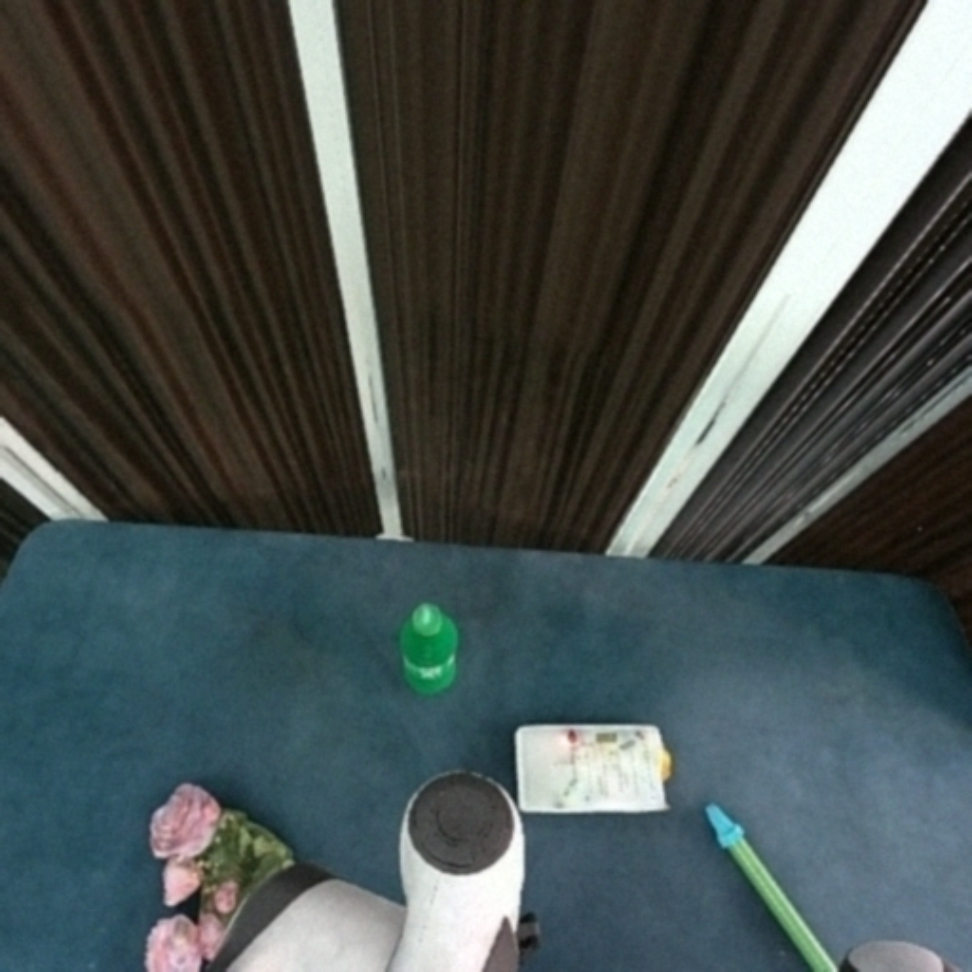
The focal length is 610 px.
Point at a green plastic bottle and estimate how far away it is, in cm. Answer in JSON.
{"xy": [424, 659], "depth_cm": 65.8}
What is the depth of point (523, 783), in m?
0.712
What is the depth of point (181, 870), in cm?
65.1
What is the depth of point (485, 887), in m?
0.365
